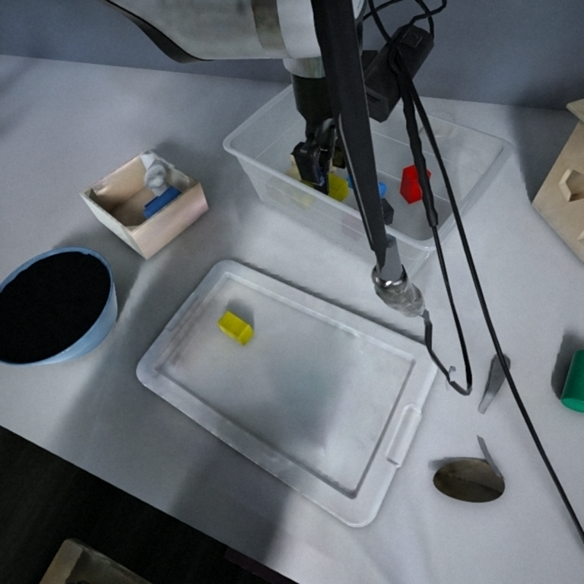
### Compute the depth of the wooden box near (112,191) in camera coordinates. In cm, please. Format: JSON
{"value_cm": 61.2}

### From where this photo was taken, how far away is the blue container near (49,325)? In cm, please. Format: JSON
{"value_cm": 47.0}

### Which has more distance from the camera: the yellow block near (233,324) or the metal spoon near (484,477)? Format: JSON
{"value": "yellow block"}

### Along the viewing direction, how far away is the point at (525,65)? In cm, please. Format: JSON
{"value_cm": 59.7}

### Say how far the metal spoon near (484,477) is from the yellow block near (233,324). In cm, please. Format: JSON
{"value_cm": 31.5}

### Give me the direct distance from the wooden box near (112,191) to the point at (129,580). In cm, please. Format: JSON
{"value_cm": 55.8}

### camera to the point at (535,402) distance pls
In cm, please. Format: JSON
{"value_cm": 40.7}

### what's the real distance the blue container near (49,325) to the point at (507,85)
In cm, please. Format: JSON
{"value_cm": 78.9}

